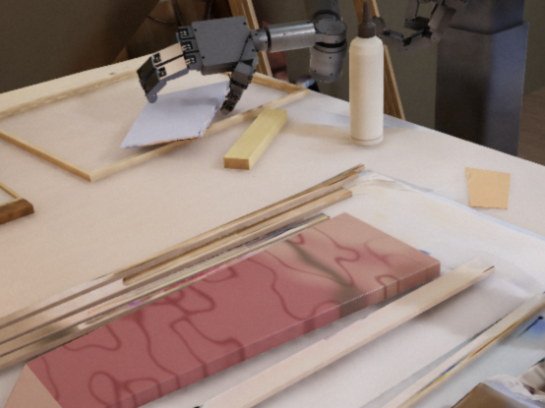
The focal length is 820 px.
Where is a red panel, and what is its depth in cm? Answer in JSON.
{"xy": [300, 295], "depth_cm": 94.5}
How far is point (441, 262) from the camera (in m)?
1.024
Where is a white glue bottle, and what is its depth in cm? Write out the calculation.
Pixel: (365, 81)
Edges: (366, 38), (366, 146)
Apparent span = 146 - 38 = 108 px
Actual span ~ 18.6 cm
Depth = focal length * actual span / apparent span = 820 * 18.6 / 108 = 141.2 cm
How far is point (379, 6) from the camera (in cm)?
329.7
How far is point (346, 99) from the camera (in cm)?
334.2
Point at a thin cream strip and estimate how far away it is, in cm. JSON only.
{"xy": [420, 387], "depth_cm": 84.4}
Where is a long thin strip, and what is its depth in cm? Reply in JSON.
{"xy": [472, 270], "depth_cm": 99.1}
